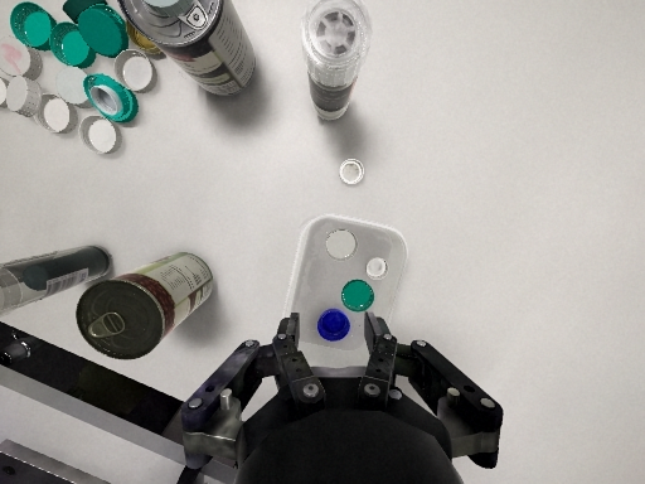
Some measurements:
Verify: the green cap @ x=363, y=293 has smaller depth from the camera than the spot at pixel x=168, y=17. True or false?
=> false
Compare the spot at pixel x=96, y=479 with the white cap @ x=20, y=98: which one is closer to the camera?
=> the white cap @ x=20, y=98
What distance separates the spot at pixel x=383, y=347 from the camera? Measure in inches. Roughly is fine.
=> Estimated at 6 inches.
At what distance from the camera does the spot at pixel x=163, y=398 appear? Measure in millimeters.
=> It's roughly 546 millimeters from the lens.
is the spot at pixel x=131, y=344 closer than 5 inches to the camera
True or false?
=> false
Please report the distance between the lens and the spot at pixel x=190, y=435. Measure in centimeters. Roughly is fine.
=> That's 11 centimeters.
